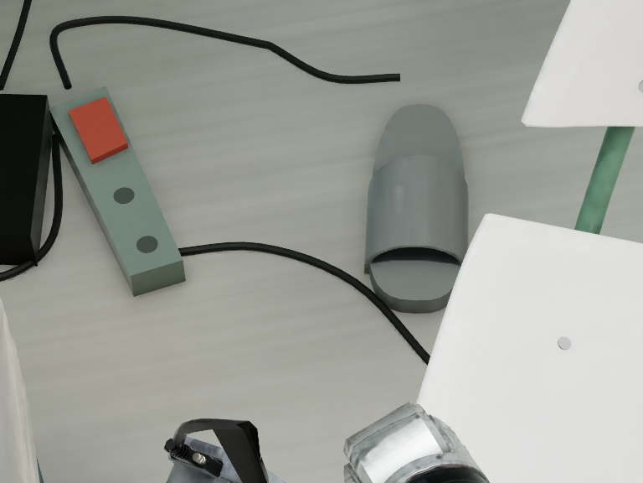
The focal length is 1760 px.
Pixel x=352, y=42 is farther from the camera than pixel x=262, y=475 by 1.16 m.
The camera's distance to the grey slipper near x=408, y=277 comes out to 1.78 m.
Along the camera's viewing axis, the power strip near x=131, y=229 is 1.81 m out.
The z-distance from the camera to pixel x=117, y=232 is 1.81 m.
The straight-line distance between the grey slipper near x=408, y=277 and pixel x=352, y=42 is 0.37 m.
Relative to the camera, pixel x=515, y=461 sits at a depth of 1.17 m.
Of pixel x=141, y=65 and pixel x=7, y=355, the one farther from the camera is pixel x=141, y=65.
